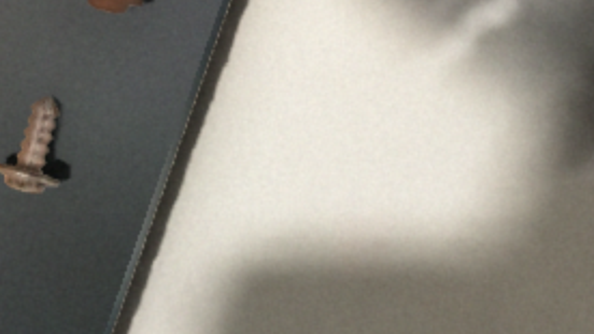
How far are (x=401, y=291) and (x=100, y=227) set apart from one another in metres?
0.040

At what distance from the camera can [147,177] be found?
0.449 feet

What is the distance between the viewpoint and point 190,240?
150mm

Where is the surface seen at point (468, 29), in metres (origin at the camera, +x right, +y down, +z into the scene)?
(0.020, -0.016, 0.147)

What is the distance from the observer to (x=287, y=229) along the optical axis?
0.151m

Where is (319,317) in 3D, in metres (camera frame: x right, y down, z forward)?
(0.003, 0.019, 0.154)

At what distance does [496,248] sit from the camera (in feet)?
0.506

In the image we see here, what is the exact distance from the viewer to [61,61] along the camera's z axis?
0.435 ft

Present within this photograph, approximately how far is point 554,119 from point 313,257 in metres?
0.033

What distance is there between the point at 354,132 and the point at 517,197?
2.2 centimetres

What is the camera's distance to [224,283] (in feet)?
0.499

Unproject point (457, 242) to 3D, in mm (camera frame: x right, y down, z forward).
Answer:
(19, 9, 154)

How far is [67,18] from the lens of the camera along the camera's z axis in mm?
131

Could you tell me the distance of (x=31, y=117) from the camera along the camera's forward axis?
132mm

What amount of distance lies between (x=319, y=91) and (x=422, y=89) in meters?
0.012

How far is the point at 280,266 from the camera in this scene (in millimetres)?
152

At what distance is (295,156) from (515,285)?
32 mm

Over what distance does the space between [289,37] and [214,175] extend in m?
0.019
